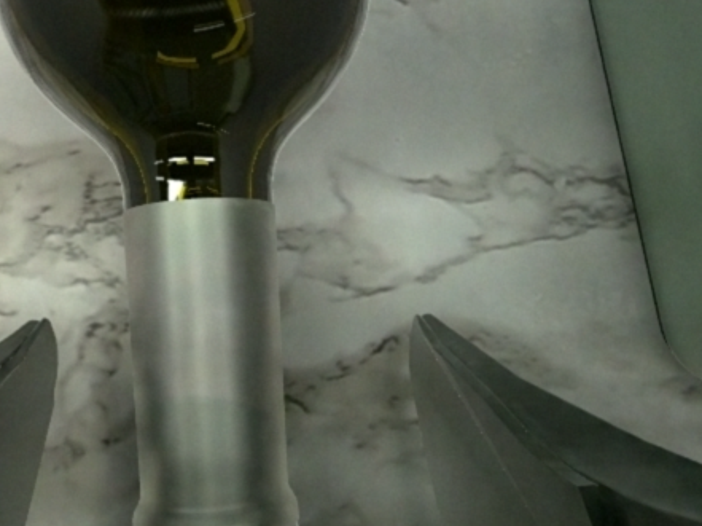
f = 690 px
[request] Which sits nearest the claw tips: the surface at x=430, y=276 or the surface at x=686, y=271?
[reply] surface at x=430, y=276
[request] How far is the surface at x=491, y=246 from the end of the gripper fingers in inches? Roughly is fine. Leave out the unit.
[reply] 3
[request] Say the depth of the dark wine bottle at x=152, y=11. Give it in inches. Roughly is fine. Leave out the unit.
[reply] 4
